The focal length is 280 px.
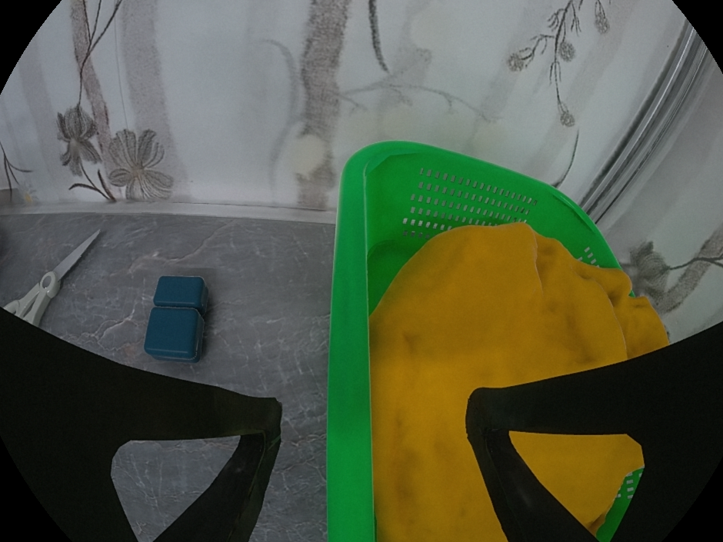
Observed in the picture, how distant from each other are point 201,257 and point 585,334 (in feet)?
1.031

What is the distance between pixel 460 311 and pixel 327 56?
22.3 cm

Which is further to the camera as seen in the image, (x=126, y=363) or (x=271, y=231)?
(x=271, y=231)

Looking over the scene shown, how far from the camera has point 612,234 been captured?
0.283 meters

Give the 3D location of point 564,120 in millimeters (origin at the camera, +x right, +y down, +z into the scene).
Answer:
(232, -172, 226)

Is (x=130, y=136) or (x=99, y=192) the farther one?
(x=99, y=192)

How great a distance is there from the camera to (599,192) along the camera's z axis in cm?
27.6

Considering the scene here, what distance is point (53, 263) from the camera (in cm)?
16.8

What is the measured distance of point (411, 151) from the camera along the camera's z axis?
199 millimetres

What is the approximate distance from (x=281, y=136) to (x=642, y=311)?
0.363 meters

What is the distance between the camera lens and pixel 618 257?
275 millimetres

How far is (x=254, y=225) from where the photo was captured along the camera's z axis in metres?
0.255

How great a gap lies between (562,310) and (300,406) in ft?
0.666

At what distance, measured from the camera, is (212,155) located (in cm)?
24.4

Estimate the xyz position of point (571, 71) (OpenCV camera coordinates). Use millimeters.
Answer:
(219, -207, 177)

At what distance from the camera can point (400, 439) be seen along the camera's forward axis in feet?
0.418

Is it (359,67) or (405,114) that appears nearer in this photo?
(359,67)
